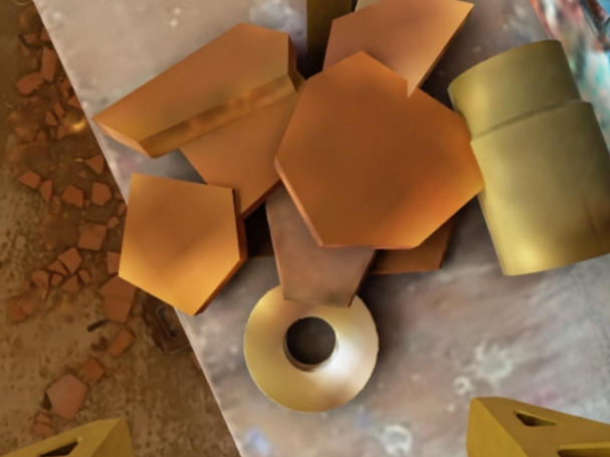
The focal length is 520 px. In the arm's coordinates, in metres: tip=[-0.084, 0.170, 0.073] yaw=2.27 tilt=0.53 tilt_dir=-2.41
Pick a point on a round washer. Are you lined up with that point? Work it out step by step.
Round washer: at (349, 373)
Where the gripper would land: (305, 349)
Error right in the image ≈ 0.015 m
Error up in the image ≈ -0.006 m
Image right, in the arm's axes = (cos(yaw), sin(yaw)) = (cos(2.27), sin(2.27)) = (-0.644, 0.765)
Image up, in the arm's axes = (-sin(yaw), cos(yaw)) = (-0.765, -0.644)
Move = error right · image right + error up · image up = 0.015 · (-0.644, 0.765) + (-0.006) · (-0.765, -0.644) = (-0.005, 0.015) m
New position = tip + move = (-0.084, 0.170) + (-0.005, 0.015) = (-0.089, 0.185) m
Length of the move = √((-0.005)² + 0.015²) = 0.016 m
Lined up (within 0.02 m)? 0.016 < 0.02, so yes
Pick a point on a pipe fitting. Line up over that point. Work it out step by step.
Pipe fitting: at (541, 111)
Where the gripper would land: (305, 349)
Error right in the image ≈ 0.075 m
Error up in the image ≈ 0.071 m
Image right, in the arm's axes = (cos(yaw), sin(yaw)) = (cos(2.27), sin(2.27)) = (-0.644, 0.765)
Image up, in the arm's axes = (-sin(yaw), cos(yaw)) = (-0.765, -0.644)
Move = error right · image right + error up · image up = 0.075 · (-0.644, 0.765) + 0.071 · (-0.765, -0.644) = (-0.103, 0.012) m
New position = tip + move = (-0.084, 0.170) + (-0.103, 0.012) = (-0.187, 0.182) m
Length of the move = √((-0.103)² + 0.012²) = 0.104 m
Lined up already (within 0.02 m)? 0.104 ≥ 0.02, so no
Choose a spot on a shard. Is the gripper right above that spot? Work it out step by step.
Shard: at (244, 72)
Where the gripper would land: (305, 349)
Error right in the image ≈ -0.014 m
Error up in the image ≈ 0.095 m
Image right, in the arm's axes = (cos(yaw), sin(yaw)) = (cos(2.27), sin(2.27)) = (-0.644, 0.765)
Image up, in the arm's axes = (-sin(yaw), cos(yaw)) = (-0.765, -0.644)
Move = error right · image right + error up · image up = -0.014 · (-0.644, 0.765) + 0.095 · (-0.765, -0.644) = (-0.064, -0.072) m
New position = tip + move = (-0.084, 0.170) + (-0.064, -0.072) = (-0.148, 0.098) m
Length of the move = √((-0.064)² + (-0.072)²) = 0.096 m
Lined up (within 0.02 m)? 0.096 ≥ 0.02, so no
